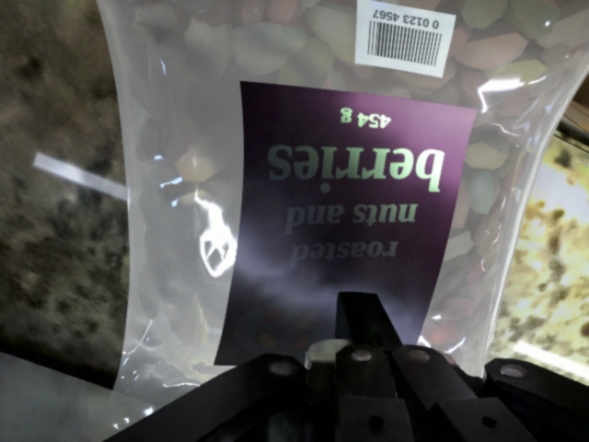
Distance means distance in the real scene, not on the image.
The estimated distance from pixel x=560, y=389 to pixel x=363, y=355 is 4.0 centimetres.
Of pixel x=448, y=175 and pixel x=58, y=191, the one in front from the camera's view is pixel x=448, y=175.
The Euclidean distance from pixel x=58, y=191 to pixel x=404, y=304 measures 13.8 centimetres.
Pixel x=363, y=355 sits 11.7 centimetres from the camera.
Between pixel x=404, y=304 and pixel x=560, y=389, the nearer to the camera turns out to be pixel x=560, y=389.
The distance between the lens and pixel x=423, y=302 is 18.1 centimetres.
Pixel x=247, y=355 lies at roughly 19.2 centimetres from the camera.
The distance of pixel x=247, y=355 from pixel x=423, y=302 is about 6.4 centimetres.
